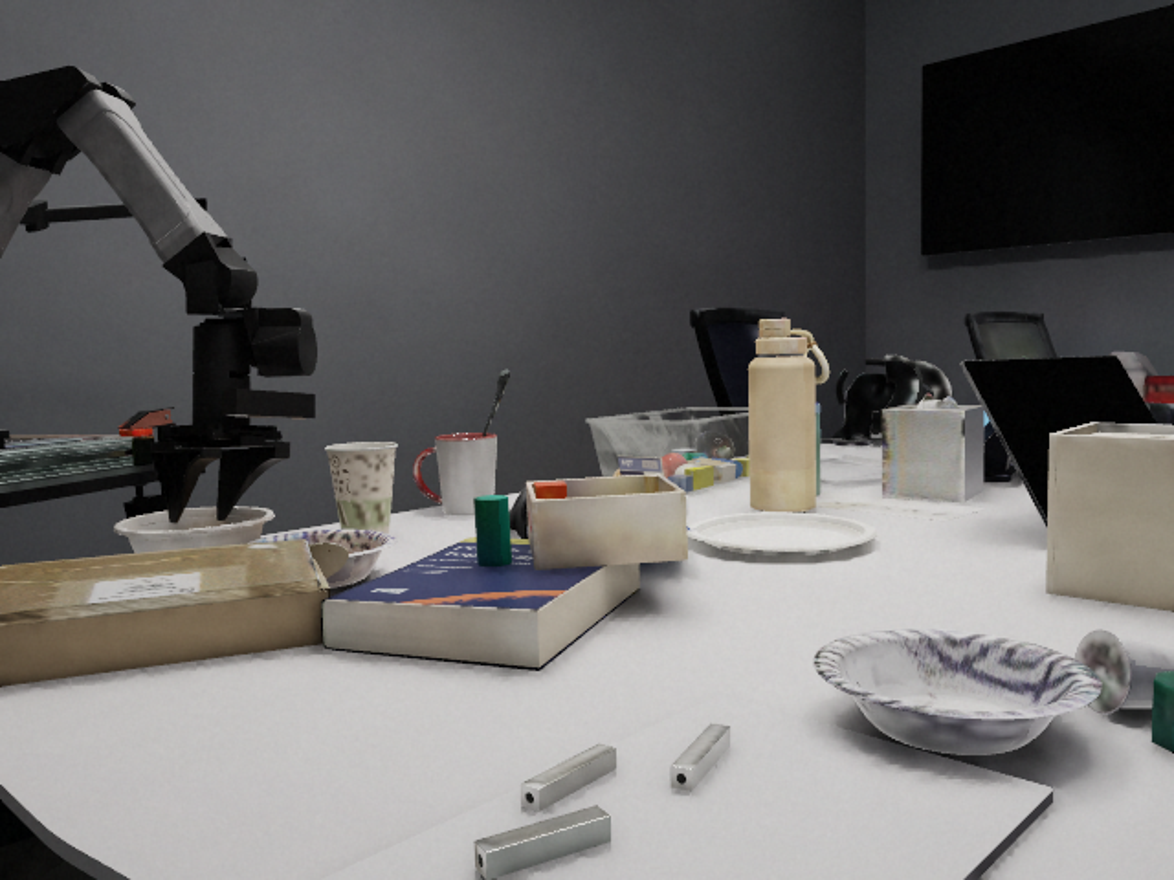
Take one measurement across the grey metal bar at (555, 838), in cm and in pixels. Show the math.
True size ≈ 6.2 cm
Edges: (475, 862), (610, 822)
Size in pixels = √((610 − 475)² + (862 − 822)²) = 141 px
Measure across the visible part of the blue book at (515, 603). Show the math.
True size ≈ 21.3 cm
Edges: (352, 587), (610, 613)
Size in pixels = √((610 − 352)² + (613 − 587)²) = 259 px
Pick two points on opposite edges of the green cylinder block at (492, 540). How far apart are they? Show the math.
True size ≈ 6.2 cm
Edges: (490, 495), (494, 566)
Size in pixels = √((494 − 490)² + (566 − 495)²) = 71 px
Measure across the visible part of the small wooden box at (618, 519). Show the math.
True size ≈ 13.3 cm
Edges: (528, 526), (686, 515)
Size in pixels = √((686 − 528)² + (526 − 515)²) = 158 px
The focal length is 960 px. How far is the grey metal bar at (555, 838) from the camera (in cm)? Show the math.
Distance = focal length × true size ÷ size in pixels = 960 × 6.2 ÷ 141 = 42.2 cm
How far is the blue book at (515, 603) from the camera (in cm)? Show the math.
Distance = focal length × true size ÷ size in pixels = 960 × 21.3 ÷ 259 = 78.9 cm
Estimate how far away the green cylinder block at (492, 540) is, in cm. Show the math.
Distance = focal length × true size ÷ size in pixels = 960 × 6.2 ÷ 71 = 83.8 cm
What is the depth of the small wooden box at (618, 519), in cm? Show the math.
Distance = focal length × true size ÷ size in pixels = 960 × 13.3 ÷ 158 = 80.8 cm
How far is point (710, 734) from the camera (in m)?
0.518
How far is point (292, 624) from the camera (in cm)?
74.6
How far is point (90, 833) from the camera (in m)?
0.466
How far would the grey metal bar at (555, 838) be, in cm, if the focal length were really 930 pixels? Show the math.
Distance = focal length × true size ÷ size in pixels = 930 × 6.2 ÷ 141 = 40.9 cm
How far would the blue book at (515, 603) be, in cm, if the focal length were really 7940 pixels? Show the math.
Distance = focal length × true size ÷ size in pixels = 7940 × 21.3 ÷ 259 = 653.0 cm
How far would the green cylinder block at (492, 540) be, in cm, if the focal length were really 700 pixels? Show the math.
Distance = focal length × true size ÷ size in pixels = 700 × 6.2 ÷ 71 = 61.1 cm
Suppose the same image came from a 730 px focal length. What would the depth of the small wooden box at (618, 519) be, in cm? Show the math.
Distance = focal length × true size ÷ size in pixels = 730 × 13.3 ÷ 158 = 61.4 cm
